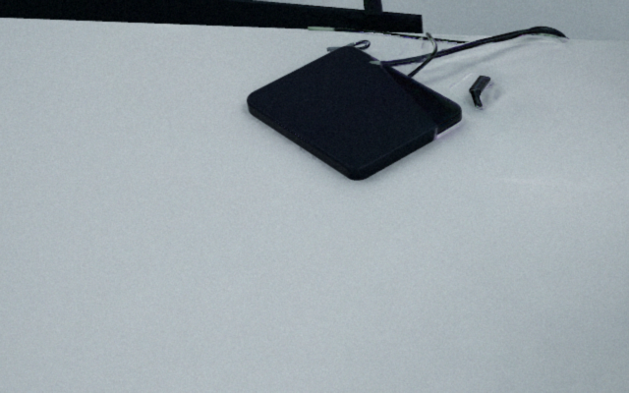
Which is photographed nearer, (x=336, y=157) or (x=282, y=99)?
(x=336, y=157)

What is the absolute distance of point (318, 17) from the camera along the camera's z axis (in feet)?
4.52

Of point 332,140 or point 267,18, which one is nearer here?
point 332,140

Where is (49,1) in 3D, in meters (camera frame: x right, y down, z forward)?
(-0.306, -0.225, 1.464)

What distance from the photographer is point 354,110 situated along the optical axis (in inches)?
46.37

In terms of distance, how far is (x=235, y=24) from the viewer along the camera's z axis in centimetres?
141.4

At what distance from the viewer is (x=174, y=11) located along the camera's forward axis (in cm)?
142.5

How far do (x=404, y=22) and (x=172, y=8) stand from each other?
26.6 centimetres

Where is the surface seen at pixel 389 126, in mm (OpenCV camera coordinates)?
(68, -64, 1154)

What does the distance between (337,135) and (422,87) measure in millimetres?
100

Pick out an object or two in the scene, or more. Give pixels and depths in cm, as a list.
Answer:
- small black clip (475, 89): 117.6 cm
- black box (333, 101): 119.2 cm

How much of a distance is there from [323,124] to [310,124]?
0.042 feet

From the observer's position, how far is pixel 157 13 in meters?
1.43

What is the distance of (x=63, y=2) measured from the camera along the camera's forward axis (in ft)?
4.79

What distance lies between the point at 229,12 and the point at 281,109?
253 mm

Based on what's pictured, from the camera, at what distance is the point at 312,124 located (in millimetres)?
1170

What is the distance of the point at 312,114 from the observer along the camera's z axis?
46.51 inches

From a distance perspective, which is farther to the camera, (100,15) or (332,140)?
(100,15)
